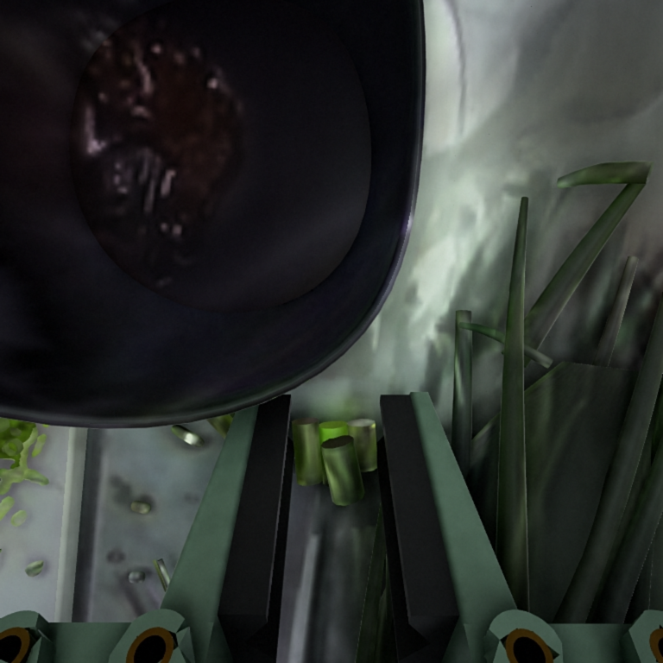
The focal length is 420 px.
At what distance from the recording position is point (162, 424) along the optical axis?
0.08 meters

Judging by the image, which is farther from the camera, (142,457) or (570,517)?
(142,457)

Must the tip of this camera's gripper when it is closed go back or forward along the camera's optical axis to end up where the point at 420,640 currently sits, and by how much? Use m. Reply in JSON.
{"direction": "back", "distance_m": 0.037}

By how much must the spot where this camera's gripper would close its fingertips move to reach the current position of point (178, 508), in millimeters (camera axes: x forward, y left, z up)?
(21, 49, -30)

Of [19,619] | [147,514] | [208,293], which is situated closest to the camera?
[19,619]

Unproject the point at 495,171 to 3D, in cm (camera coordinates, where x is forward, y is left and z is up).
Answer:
(12.2, -4.8, 4.7)

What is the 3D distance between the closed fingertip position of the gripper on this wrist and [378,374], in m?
0.03

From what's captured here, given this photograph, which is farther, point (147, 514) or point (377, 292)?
point (147, 514)

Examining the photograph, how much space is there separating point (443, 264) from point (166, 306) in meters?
0.08

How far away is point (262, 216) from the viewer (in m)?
0.11

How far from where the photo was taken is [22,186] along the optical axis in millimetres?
97

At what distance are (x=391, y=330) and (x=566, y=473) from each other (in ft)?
0.19

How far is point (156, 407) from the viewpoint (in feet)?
0.26

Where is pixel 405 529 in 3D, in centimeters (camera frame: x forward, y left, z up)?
(7.6, -1.3, -3.6)

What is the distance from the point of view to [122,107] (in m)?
0.11

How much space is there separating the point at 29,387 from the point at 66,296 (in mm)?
31

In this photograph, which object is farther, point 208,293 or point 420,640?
point 208,293

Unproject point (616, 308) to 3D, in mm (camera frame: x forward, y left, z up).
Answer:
(120, -82, 7)

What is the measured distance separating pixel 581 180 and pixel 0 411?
13.5cm

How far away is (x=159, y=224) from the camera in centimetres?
11.1

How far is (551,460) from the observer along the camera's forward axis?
0.332ft

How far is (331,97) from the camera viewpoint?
0.10 m

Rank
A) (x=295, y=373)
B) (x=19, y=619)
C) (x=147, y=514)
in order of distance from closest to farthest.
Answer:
(x=19, y=619), (x=295, y=373), (x=147, y=514)

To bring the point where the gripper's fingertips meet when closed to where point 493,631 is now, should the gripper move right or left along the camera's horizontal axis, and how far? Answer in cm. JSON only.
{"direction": "right", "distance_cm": 2.1}

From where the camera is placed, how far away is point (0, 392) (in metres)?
0.07

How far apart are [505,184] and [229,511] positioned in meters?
0.11

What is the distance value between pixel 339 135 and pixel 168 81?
46mm
